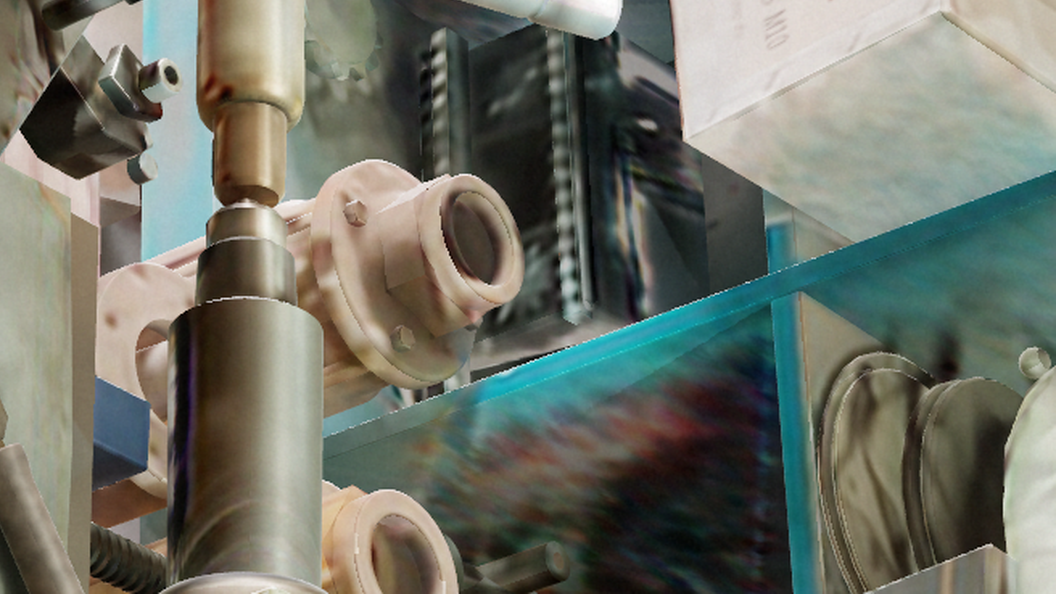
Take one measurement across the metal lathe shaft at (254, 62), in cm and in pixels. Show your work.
Real size ~ 3.7 cm
Edge pixels: (196, 62), (304, 62)
Apparent size = 304 - 196 = 108 px
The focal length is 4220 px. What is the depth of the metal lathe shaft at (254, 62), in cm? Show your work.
Distance = focal length * real size / apparent size = 4220 * 3.7 / 108 = 144.6 cm
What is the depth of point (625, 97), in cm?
284.7
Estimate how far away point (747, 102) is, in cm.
226.4
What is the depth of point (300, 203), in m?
2.455
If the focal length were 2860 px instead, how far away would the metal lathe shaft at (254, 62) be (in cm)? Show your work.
Distance = focal length * real size / apparent size = 2860 * 3.7 / 108 = 98.0 cm
